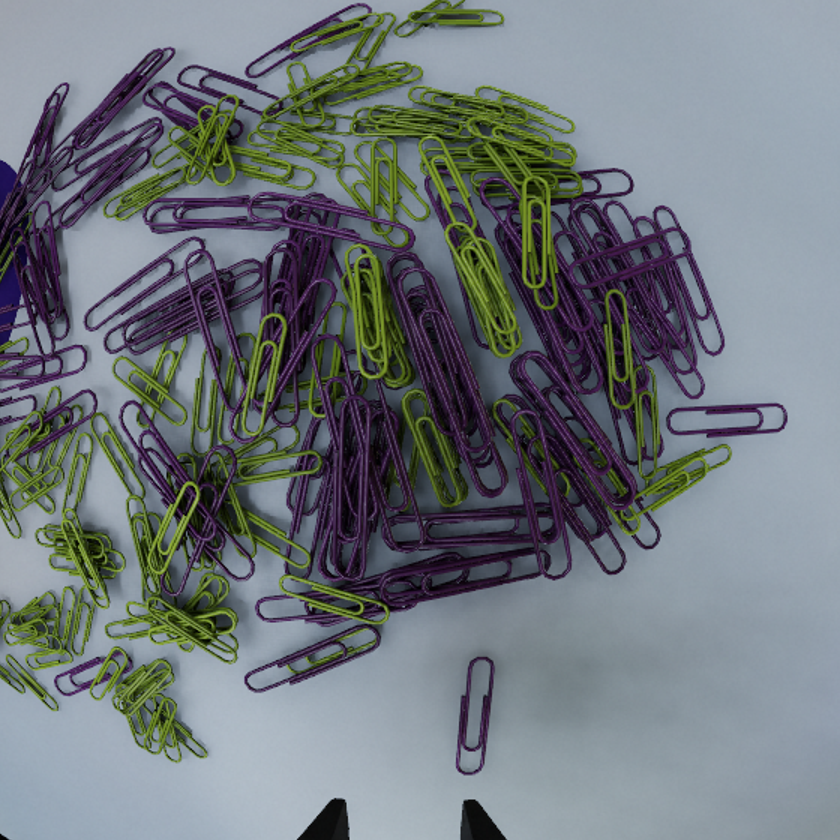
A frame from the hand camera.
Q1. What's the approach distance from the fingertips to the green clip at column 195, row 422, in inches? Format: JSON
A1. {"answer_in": 2.0}

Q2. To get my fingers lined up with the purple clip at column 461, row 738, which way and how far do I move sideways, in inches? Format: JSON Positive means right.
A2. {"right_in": 0.7}

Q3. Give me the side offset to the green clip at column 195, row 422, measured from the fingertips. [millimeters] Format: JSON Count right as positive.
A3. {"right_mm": -61}

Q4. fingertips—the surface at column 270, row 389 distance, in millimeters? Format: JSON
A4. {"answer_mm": 113}

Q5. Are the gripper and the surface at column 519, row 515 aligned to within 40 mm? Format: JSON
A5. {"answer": false}

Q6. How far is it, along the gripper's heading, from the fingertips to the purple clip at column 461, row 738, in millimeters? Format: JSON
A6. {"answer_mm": 47}

